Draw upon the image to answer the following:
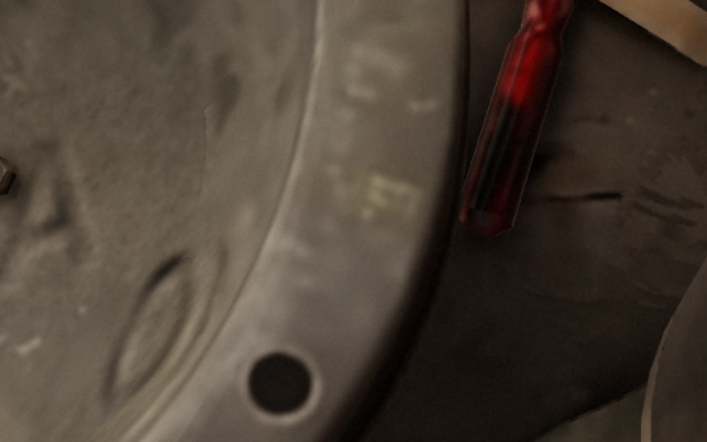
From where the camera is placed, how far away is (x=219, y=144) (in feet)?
0.99

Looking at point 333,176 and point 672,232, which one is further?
point 672,232

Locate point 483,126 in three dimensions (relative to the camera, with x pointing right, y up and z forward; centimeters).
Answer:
(4.3, 3.1, 40.4)

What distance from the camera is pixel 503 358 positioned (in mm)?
387

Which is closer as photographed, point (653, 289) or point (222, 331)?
point (222, 331)

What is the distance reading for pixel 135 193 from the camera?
0.32m

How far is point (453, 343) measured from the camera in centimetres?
39.1

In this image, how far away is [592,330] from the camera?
38.8cm

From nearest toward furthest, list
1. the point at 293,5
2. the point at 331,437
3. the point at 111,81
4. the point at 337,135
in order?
the point at 331,437
the point at 337,135
the point at 293,5
the point at 111,81

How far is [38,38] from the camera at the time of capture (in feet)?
1.15

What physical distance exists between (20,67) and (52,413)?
0.11m

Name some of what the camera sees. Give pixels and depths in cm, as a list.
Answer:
- flat beige strip (694, 28): 41.5 cm
- small nut (4, 166): 34.1 cm
- red handled screwdriver (511, 141): 39.3 cm

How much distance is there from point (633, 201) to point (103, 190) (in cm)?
17.4

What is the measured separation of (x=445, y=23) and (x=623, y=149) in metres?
0.19

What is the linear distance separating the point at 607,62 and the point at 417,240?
227 mm

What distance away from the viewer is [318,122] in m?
0.22

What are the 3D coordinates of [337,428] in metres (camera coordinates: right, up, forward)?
(-0.003, -0.034, 0.201)

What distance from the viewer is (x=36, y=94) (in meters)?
0.35
